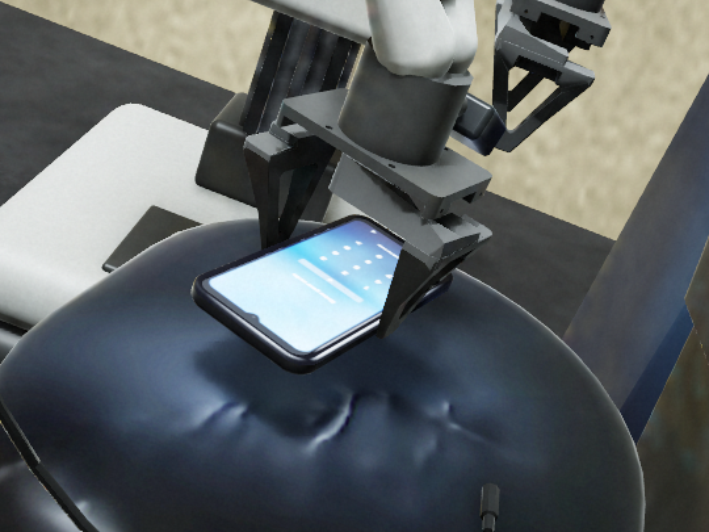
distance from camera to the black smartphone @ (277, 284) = 53.0 centimeters.
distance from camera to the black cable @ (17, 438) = 29.0 centimeters.
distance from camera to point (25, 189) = 102.6 centimeters.
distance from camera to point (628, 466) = 60.2 centimeters.
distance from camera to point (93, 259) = 94.4 centimeters.
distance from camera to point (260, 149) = 51.5 centimeters.
